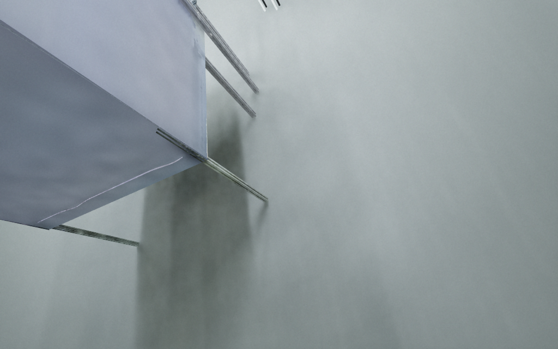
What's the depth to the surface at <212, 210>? Roughly 7.0 feet.
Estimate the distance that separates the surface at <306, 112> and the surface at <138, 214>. Roughly 5.6 feet.
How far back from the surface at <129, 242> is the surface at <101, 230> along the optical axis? Roughly 1.3 feet.
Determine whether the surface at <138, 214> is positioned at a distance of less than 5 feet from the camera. No.
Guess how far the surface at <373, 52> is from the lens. Roughly 6.7 feet.
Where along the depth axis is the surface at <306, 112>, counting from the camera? Roughly 6.9 feet.
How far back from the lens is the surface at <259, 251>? Roughly 5.9 feet.
